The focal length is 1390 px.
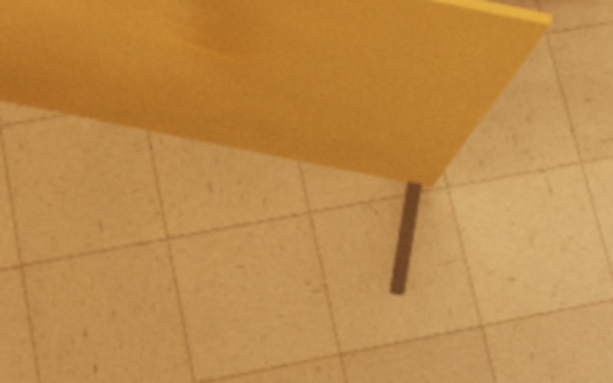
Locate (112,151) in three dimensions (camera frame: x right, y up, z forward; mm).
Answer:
(-413, 85, 2958)

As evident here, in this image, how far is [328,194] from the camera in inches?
117.34

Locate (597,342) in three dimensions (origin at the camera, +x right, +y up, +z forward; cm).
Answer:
(61.2, -31.7, 295.7)

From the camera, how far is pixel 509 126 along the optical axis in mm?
3057

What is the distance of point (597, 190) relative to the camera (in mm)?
3041

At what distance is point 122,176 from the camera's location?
294.7cm

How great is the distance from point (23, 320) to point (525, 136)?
3.740ft

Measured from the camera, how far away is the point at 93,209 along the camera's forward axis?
2.924m

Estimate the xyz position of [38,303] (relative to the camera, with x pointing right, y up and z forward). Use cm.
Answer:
(-54.9, -22.9, 286.5)

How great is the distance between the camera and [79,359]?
284.6cm

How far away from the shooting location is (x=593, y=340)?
2.958 metres

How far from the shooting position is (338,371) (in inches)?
113.79

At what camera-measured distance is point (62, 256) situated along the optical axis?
9.493ft
